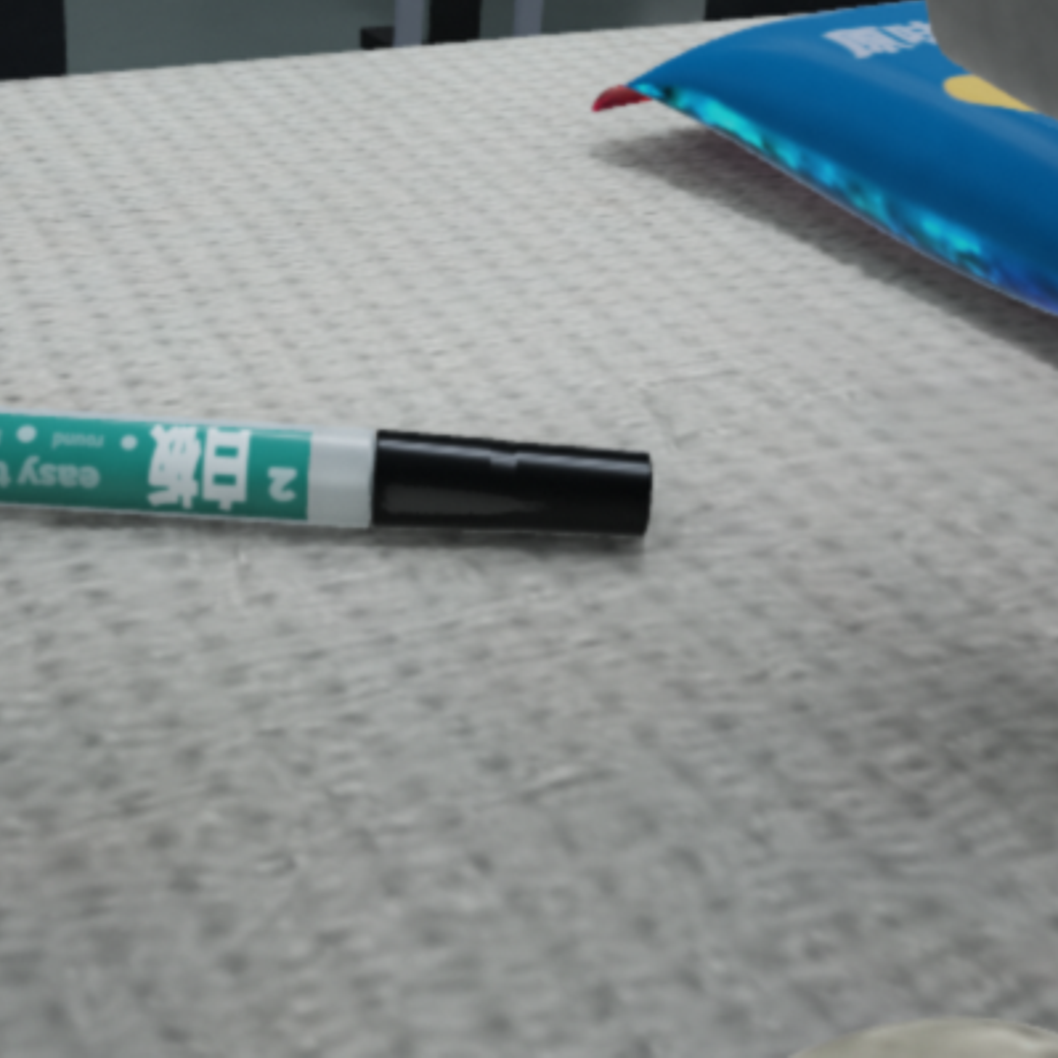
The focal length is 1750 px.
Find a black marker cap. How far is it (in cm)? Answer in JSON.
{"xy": [505, 499], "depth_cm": 27.5}
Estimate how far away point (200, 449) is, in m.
0.278
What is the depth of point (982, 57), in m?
0.215
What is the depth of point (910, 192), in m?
0.381
